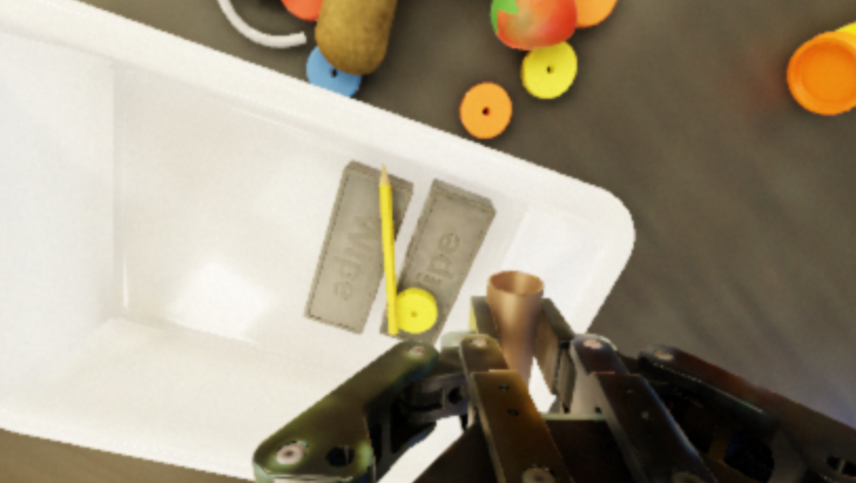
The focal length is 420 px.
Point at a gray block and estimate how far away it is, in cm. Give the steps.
Position in the image: (349, 227)
Endpoints: (325, 238), (383, 255)
Size in pixels = √((383 − 325)² + (255 − 238)²) = 60 px
Actual size ≈ 4.3 cm
Depth = focal length × actual size / size in pixels = 420 × 4.3 / 60 = 30.1 cm
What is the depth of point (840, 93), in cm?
26.4
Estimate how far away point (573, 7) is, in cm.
24.0
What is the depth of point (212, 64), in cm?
18.9
